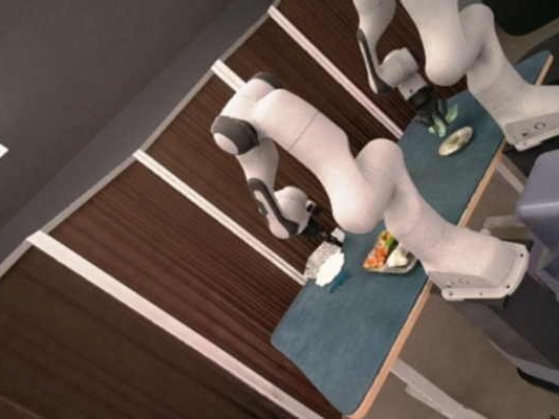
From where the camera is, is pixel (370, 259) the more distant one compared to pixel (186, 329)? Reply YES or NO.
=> NO
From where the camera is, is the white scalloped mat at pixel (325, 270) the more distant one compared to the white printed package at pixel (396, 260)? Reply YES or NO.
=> YES
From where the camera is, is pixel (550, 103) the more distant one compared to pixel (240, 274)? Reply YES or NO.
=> NO
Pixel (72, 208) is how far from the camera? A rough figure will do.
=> Around 1.4 meters.
